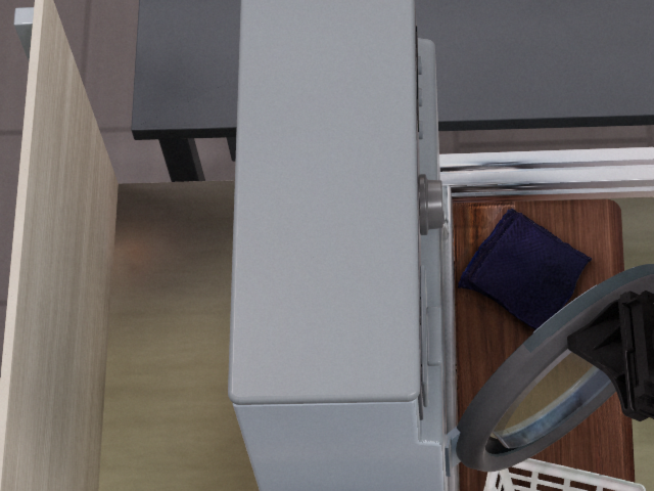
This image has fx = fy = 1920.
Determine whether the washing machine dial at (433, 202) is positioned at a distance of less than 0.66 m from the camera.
No
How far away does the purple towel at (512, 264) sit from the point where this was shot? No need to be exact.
Roughly 2.0 m
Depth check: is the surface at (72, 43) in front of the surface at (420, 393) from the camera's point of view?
No
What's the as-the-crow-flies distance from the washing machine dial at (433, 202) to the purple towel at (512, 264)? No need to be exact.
Roughly 0.5 m
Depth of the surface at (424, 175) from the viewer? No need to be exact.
Roughly 1.5 m
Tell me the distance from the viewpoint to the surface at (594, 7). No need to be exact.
Roughly 2.3 m
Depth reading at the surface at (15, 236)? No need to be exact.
Roughly 1.7 m
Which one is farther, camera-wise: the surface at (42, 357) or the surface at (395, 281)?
The surface at (42, 357)
